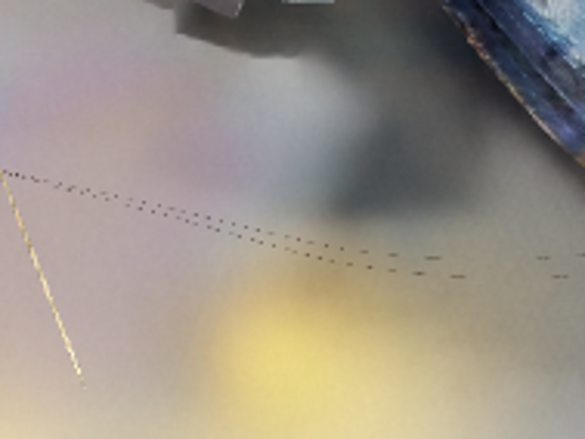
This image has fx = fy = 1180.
[request] Judge whether the spot at (x=434, y=75) lies more than 200 mm away from the camera. (Y/N)
[reply] Y.
[request] Which of the spot at (x=360, y=301) and the spot at (x=184, y=38) is the camera farther from?
[reply] The spot at (x=184, y=38).
[request] Let me know the depth of the spot at (x=376, y=285).
[reply] 259 mm.
[request] In this picture, how far from the camera is the spot at (x=137, y=378)?
[reply] 238 mm.
[request] Say the depth of the spot at (x=277, y=366).
[reply] 243 mm.
[request] What depth would a depth sensor at the camera report for the spot at (x=208, y=202)?
[reply] 272 mm.
